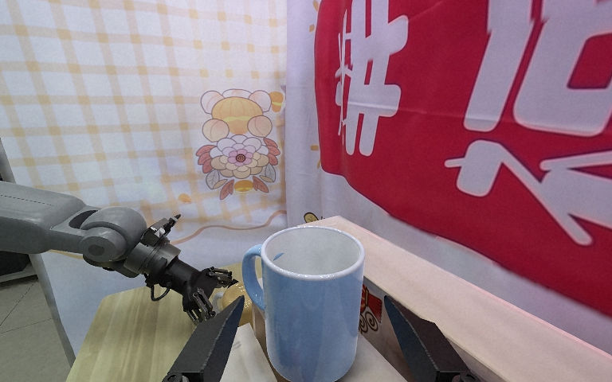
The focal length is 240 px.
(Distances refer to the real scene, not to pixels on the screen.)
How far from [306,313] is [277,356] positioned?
0.05 m

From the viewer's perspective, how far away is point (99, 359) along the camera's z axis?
0.44m

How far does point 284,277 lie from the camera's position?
15.2cm

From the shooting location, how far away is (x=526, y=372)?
128 mm

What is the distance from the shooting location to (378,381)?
0.588ft

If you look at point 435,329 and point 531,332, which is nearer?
point 435,329

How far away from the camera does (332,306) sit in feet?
0.51

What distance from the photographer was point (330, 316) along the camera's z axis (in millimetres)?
157

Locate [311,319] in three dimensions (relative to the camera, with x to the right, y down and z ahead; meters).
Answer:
(0.004, 0.084, 0.156)

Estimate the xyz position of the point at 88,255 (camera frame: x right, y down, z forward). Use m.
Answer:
(-0.355, 0.106, 0.389)

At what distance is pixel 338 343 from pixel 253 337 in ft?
0.53

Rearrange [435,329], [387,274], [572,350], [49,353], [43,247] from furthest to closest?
[49,353] → [43,247] → [387,274] → [572,350] → [435,329]

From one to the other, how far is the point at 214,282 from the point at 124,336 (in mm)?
218

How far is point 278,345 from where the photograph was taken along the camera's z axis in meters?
0.17

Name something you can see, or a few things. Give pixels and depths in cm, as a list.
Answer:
- light blue mug (316, 307): 15.3 cm

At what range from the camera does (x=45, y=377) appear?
1.13 metres

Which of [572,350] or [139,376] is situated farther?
[139,376]

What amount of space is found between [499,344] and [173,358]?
51.1 centimetres
